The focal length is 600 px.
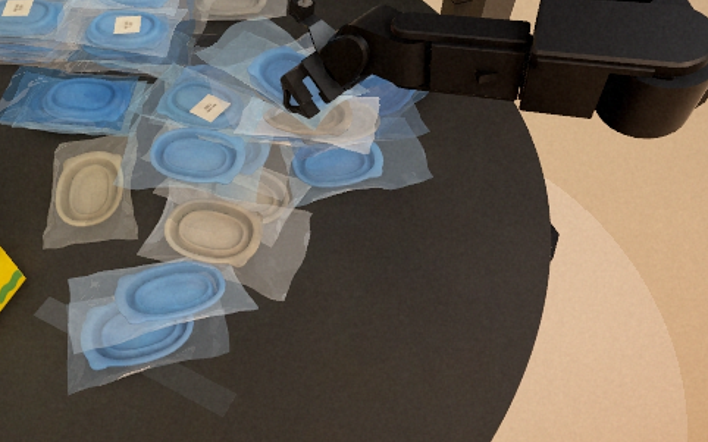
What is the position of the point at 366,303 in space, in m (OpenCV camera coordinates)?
(0.016, 0.109, 0.790)

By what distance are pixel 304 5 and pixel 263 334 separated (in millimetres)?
428

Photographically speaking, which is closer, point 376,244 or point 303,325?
point 303,325

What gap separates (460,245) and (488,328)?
0.127 m

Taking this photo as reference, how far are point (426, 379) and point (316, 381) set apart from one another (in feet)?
0.442

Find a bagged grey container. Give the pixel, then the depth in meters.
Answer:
(87, 184), 0.858 meters

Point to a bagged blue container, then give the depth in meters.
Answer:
(81,13), 0.993 meters

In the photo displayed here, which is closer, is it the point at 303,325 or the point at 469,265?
the point at 303,325

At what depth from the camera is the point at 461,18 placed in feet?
2.220

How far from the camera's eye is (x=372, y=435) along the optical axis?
69.2 cm

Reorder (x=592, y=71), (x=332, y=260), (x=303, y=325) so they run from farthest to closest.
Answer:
(x=332, y=260) > (x=303, y=325) > (x=592, y=71)

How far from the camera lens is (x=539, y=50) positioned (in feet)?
1.997

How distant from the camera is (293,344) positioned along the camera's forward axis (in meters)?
0.750

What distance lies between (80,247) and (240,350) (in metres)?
0.282

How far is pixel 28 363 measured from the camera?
2.338 ft

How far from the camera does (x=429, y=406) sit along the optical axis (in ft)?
2.350

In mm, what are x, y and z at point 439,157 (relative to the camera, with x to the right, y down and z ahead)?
(133, -99, 945)

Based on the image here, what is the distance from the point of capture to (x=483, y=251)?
84.8cm

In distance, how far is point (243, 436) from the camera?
2.232 feet
